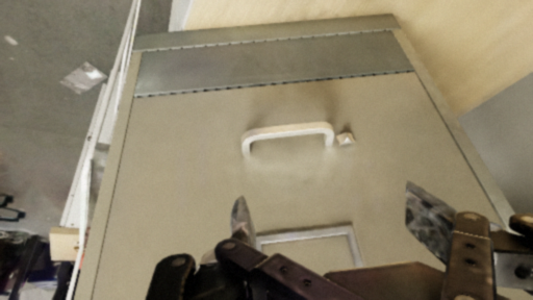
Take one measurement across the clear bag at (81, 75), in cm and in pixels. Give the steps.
True size: about 12.9 cm
Opposite edges: (76, 68), (89, 88)
Apparent size = sqrt((89 - 76)^2 + (88 - 68)^2) = 24 px
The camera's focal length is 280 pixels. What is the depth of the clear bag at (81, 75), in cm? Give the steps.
Depth = focal length * true size / apparent size = 280 * 12.9 / 24 = 150.5 cm
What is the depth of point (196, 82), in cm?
35.0
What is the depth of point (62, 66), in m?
1.465
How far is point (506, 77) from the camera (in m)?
0.567
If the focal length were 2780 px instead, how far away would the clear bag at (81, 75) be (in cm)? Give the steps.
Depth = focal length * true size / apparent size = 2780 * 12.9 / 24 = 1494.2 cm
